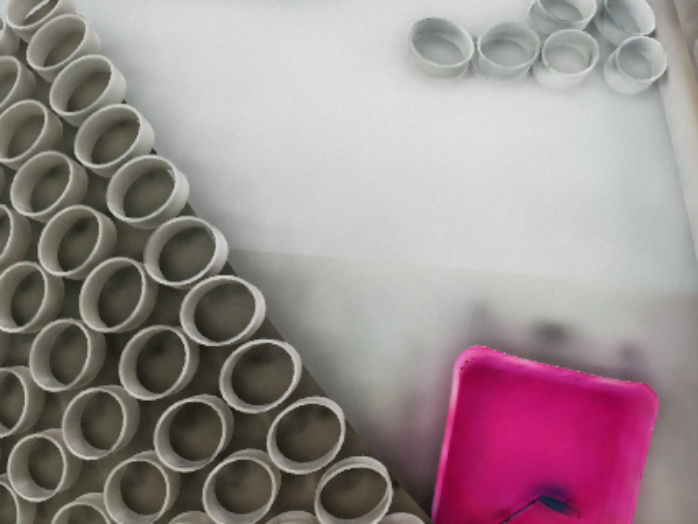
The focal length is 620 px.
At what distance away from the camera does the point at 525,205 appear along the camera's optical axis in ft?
1.016

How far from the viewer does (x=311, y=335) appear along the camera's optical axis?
303 millimetres

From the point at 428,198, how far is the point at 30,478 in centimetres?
23.9

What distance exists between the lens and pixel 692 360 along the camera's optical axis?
296 mm

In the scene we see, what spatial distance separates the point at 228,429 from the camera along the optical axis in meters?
0.252

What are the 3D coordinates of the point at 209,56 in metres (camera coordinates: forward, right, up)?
(0.324, -0.080, 0.109)

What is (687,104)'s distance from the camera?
0.291 m

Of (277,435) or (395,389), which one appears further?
(395,389)

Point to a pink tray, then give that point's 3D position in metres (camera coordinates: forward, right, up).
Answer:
(488, 449), at (0.291, 0.066, -0.092)

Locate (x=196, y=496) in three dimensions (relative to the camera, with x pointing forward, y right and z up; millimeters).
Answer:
(261, -72, -100)

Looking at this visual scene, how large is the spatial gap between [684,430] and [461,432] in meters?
0.124

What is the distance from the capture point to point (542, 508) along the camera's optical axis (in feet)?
0.938

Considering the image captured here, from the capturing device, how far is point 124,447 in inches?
10.42

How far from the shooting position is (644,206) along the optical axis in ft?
1.013

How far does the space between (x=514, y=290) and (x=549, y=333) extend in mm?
28

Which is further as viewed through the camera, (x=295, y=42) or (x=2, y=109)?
(x=295, y=42)

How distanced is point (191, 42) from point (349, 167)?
0.116 m

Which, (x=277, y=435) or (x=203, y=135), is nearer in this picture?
(x=277, y=435)
